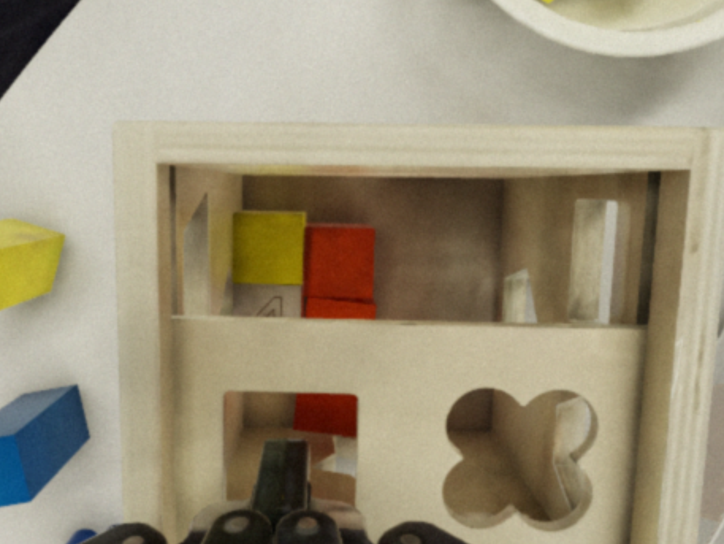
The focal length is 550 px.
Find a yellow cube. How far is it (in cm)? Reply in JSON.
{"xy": [262, 241], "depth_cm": 22.6}
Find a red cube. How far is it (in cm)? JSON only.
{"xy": [331, 245], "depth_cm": 22.6}
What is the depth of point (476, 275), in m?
0.256
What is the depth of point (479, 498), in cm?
20.7
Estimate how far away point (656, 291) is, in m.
0.135
